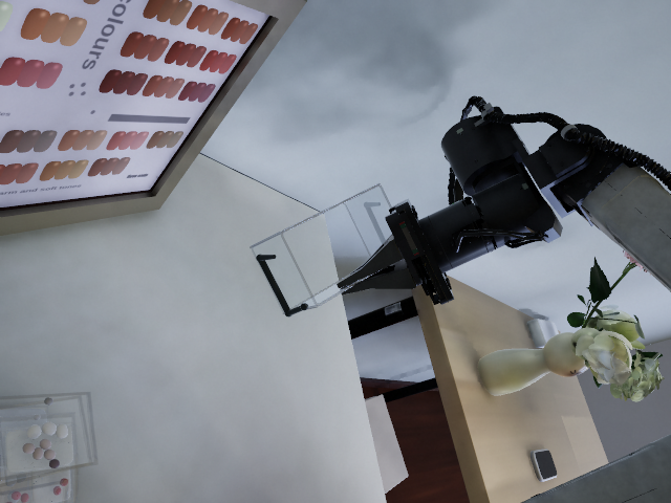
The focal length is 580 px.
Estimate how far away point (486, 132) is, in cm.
56.3
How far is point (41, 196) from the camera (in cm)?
40.0
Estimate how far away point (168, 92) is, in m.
0.41
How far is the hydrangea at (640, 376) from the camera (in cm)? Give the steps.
True size ≈ 11.0 cm
Endpoints: (624, 401), (658, 352)
Size in pixels = √((658 - 624)² + (401 - 352)²) = 60 px
Distance from the camera = focal length × true size / size in pixels = 580 × 11.0 / 60 = 106.3 cm
